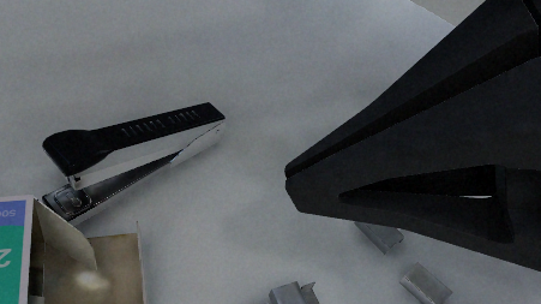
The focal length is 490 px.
From the camera's viewpoint, the farther of the spot at column 419, row 260 and the black stapler seen at column 102, row 172 is the spot at column 419, row 260.
The range from the camera to the spot at column 341, row 85 is 12.1 in.
In the depth comparison of the spot at column 64, row 285 and the spot at column 451, row 19, the closer one is the spot at column 64, row 285.
The spot at column 82, row 244 lies at roughly 7.1 in from the camera.
Between the spot at column 24, row 264 and the spot at column 234, row 198, the more distant from the lens is the spot at column 234, row 198.
